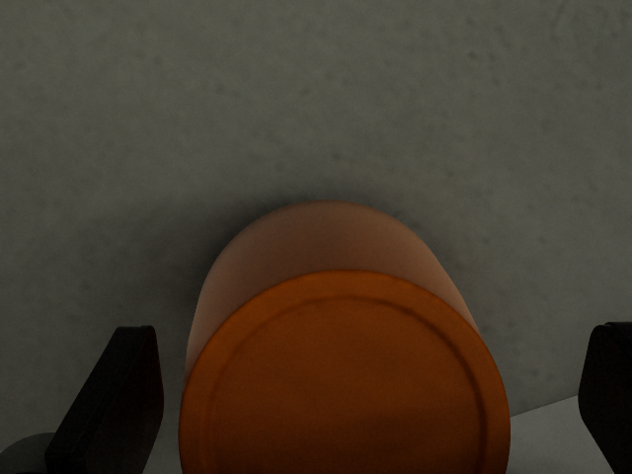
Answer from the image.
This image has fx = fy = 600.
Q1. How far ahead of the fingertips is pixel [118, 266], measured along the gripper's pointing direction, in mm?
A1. Estimated 38 mm.

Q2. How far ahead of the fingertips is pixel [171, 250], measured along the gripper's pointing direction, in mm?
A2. Estimated 40 mm.

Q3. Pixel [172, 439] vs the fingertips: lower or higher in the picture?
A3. In the picture, pixel [172, 439] appears lower than the fingertips.

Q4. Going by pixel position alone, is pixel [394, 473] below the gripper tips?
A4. Yes.

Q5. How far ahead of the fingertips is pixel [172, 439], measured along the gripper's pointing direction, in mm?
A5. Estimated 21 mm.

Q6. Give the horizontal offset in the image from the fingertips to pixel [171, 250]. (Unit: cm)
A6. Something like 5 cm left.

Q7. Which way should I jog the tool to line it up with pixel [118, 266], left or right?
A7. It's left for pixel [118, 266].

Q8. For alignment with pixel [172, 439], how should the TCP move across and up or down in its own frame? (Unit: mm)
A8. The gripper should go 52 mm left and 50 mm down.

